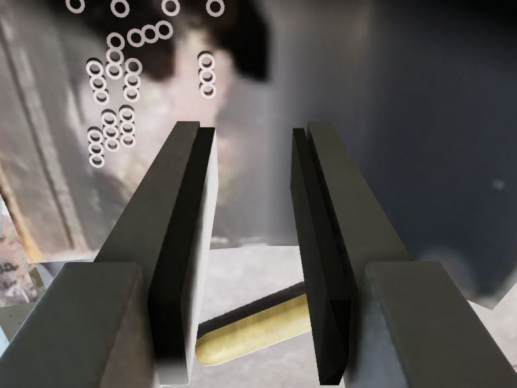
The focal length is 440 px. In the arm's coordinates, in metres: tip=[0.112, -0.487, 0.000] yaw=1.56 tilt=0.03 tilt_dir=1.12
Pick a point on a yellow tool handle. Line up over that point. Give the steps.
Yellow tool handle: at (246, 339)
Where the gripper would land: (249, 100)
Error right in the picture ≈ -0.001 m
Error up in the picture ≈ -0.091 m
Picture right, in the arm's axes = (cos(yaw), sin(yaw)) = (cos(1.56), sin(1.56)) = (0.011, 1.000)
Picture up, in the arm's axes = (-sin(yaw), cos(yaw)) = (-1.000, 0.011)
Move = error right × picture right + error up × picture up = -0.001 × (0.011, 1.000) + (-0.091) × (-1.000, 0.011) = (0.091, -0.002) m
Goal = tip + move = (0.112, -0.487) + (0.091, -0.002) = (0.203, -0.489) m
Distance to move = √(0.091² + (-0.002)²) = 0.091 m
Lined up already (within 0.02 m)? 0.091 ≥ 0.02, so no
